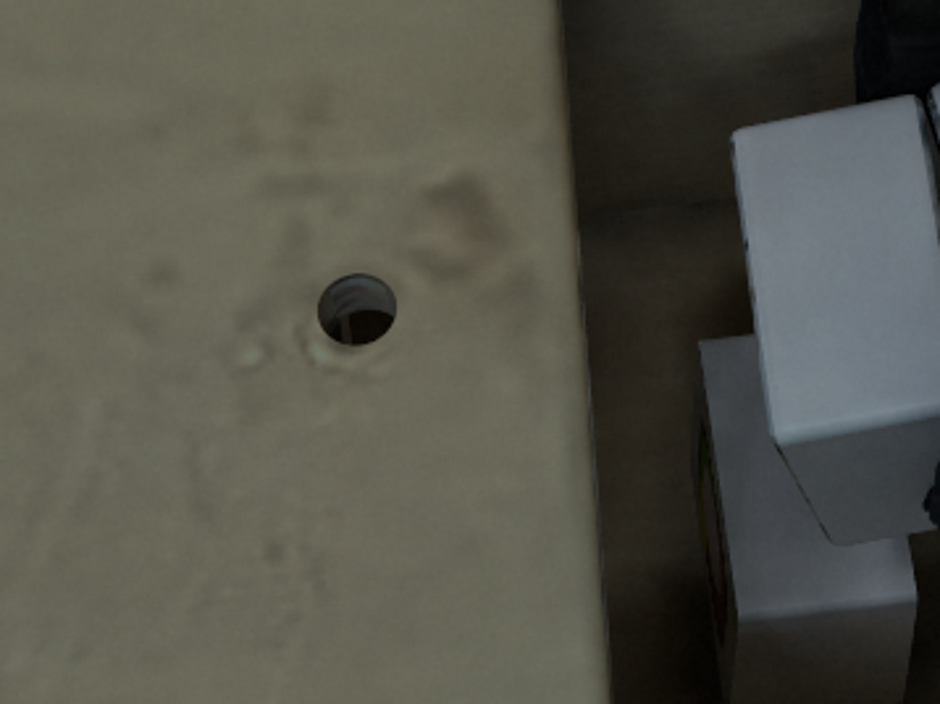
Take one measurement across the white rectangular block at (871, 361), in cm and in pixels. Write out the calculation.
Actual span ≈ 4.9 cm
Opposite edges: (829, 110), (900, 535)
Span in pixels = √((900 − 829)² + (535 − 110)²) = 431 px
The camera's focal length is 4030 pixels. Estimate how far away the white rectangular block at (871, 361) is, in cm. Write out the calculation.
Depth = focal length × actual span / span in pixels = 4030 × 4.9 / 431 = 45.8 cm
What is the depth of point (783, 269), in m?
0.428
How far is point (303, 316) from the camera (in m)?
0.419
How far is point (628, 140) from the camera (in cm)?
50.9
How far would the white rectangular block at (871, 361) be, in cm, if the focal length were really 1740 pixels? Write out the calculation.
Depth = focal length × actual span / span in pixels = 1740 × 4.9 / 431 = 19.8 cm
